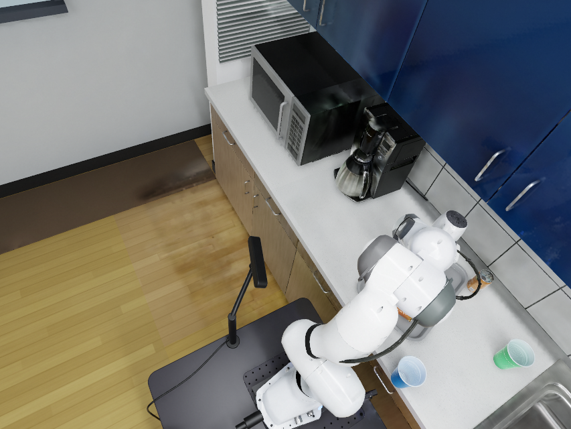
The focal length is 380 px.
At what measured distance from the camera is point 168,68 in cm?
240.9

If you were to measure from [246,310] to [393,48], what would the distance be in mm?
1635

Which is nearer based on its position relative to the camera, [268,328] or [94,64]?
[268,328]

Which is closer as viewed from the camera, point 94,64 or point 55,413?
point 55,413

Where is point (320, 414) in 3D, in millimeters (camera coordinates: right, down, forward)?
(114, 644, 1237)

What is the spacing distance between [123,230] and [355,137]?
5.352ft

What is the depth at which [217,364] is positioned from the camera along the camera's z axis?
1303 millimetres

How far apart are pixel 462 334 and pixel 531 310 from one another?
305mm

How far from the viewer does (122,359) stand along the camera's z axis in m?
2.033

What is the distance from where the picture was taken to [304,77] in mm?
1642

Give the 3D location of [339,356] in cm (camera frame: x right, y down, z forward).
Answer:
(11.6, 30.8, 83.3)

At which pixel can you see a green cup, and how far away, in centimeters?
[511,358], 126.5 centimeters

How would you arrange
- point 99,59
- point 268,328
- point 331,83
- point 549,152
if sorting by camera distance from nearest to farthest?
point 549,152
point 268,328
point 331,83
point 99,59

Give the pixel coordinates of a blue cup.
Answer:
(414, 371)

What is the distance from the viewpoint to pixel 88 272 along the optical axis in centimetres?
228.2

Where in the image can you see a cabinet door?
(262, 218)

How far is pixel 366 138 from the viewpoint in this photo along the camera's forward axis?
4.931ft

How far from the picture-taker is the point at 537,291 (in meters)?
1.415

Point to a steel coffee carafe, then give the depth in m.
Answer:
[352,173], 1.614 m

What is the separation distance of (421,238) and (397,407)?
2.953ft

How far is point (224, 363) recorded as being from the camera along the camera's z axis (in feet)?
4.285
